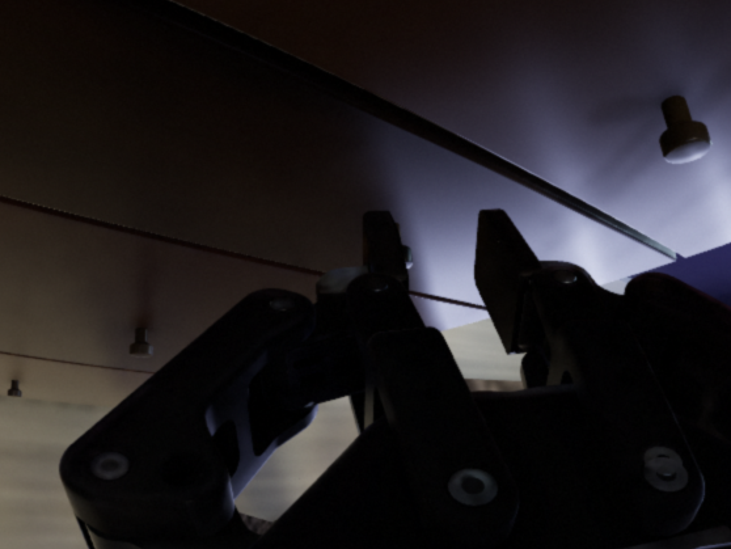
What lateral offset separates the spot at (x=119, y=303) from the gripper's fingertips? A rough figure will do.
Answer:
14 cm to the left.
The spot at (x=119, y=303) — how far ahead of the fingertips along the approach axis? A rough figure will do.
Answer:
~14 cm.
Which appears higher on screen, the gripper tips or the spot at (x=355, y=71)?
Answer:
The spot at (x=355, y=71).
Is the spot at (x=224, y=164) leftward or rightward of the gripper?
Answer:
Left.
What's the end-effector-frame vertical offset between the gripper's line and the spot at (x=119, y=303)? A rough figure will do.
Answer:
10 cm down.
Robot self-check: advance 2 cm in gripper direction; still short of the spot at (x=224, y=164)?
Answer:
Yes.
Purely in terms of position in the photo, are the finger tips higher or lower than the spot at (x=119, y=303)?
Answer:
Higher.
